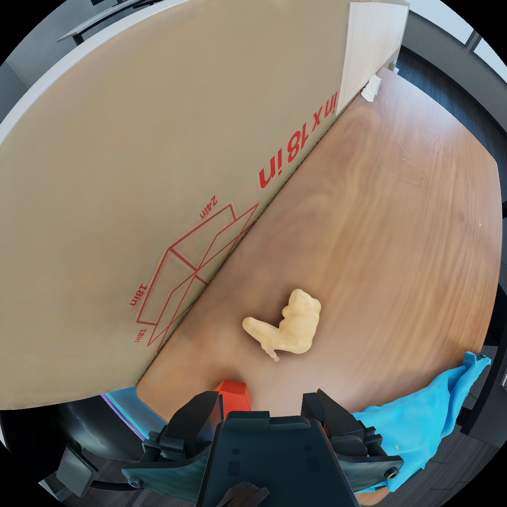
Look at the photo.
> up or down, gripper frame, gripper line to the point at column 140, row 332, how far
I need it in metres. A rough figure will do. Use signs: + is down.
-0.03
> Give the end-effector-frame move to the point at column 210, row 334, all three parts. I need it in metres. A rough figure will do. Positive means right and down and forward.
-0.04, -0.03, +0.06
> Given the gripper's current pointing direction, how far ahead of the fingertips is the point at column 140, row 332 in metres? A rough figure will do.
0.02
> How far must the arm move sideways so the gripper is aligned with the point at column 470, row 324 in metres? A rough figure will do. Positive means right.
+0.26
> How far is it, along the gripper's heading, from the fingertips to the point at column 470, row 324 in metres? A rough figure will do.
0.06
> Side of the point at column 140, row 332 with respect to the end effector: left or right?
left
